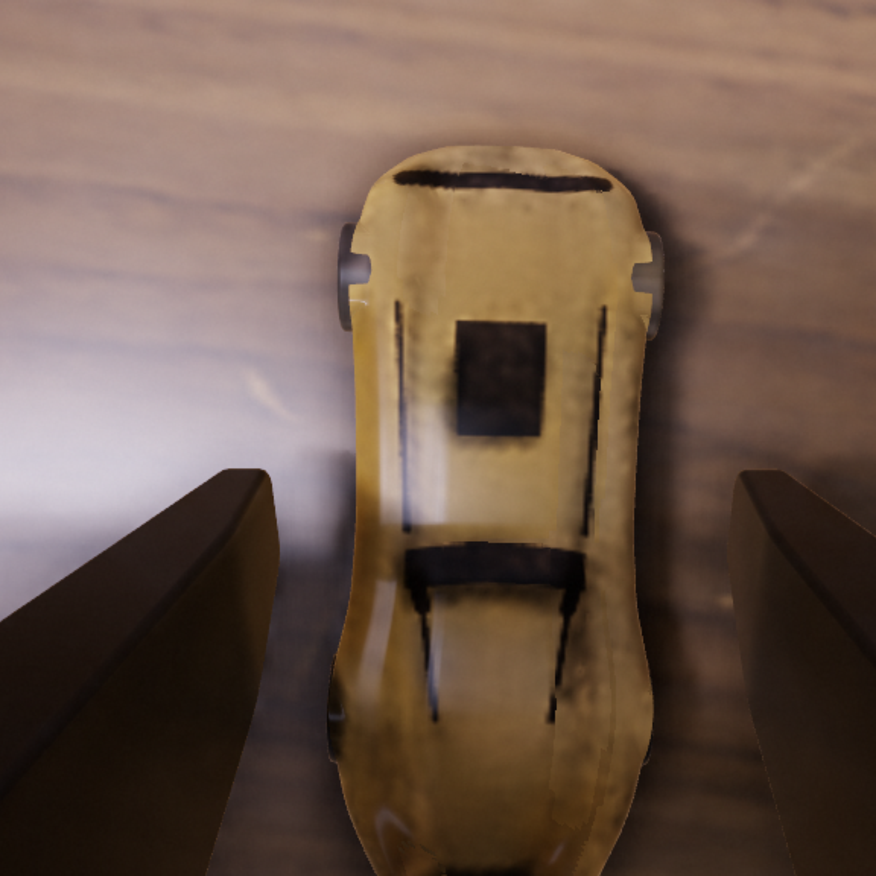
Aligning the claw with the surface at (520, 14) in the tool frame takes 2 millimetres to the right and 39 millimetres up.
To be level with the surface at (520, 14), the gripper must still advance 38 millimetres.
